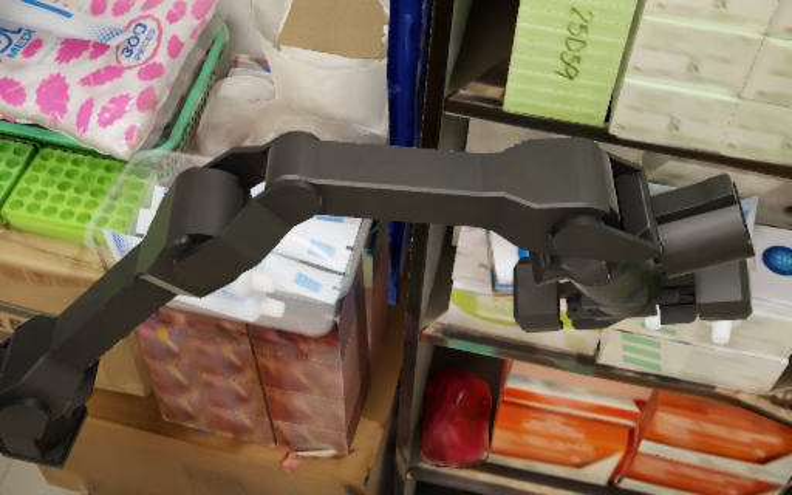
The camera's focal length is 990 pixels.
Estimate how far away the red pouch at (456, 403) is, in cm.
134.4
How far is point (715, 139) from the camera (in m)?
0.779
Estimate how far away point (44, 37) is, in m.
1.060
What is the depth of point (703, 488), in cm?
129.8
